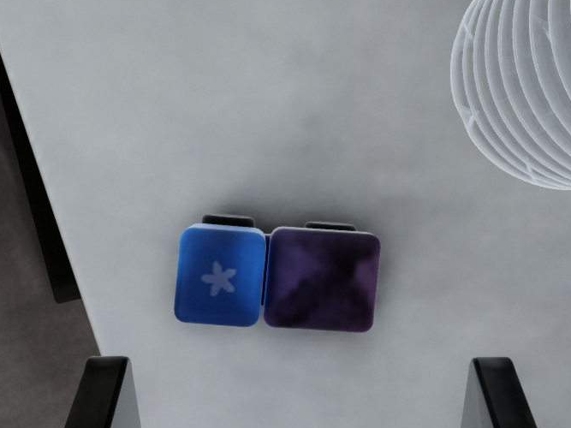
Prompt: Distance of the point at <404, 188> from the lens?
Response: 21 cm

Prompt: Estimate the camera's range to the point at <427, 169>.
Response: 21 cm

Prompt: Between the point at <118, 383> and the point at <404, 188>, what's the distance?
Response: 11 cm

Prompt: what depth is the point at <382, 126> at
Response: 21 cm

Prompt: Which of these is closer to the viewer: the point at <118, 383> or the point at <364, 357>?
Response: the point at <118, 383>

